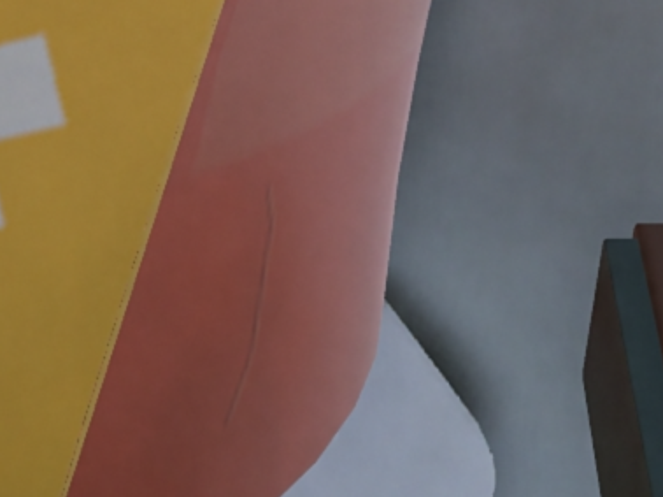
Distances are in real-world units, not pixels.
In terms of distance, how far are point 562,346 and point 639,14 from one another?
0.148ft

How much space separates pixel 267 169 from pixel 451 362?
96 millimetres

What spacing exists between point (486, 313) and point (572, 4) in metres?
0.043

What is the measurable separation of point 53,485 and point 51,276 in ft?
0.040

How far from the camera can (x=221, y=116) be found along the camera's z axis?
0.084 meters

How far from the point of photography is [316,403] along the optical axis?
0.115m

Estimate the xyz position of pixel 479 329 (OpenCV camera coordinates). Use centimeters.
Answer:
(1.9, 1.1, 18.2)

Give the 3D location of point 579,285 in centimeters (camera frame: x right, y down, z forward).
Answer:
(3.1, 0.5, 17.4)

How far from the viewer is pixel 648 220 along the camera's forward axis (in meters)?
0.167

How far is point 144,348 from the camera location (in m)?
0.084

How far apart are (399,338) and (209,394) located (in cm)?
8.7

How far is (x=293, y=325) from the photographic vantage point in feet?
0.350

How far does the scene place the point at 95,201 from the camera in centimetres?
7.9

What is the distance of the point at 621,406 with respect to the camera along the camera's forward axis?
0.387ft

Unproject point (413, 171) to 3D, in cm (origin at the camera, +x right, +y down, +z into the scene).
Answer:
(1.0, -1.0, 17.6)

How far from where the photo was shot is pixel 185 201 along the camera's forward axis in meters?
0.083

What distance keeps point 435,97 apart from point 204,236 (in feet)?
0.288

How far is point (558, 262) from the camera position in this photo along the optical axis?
0.571 ft
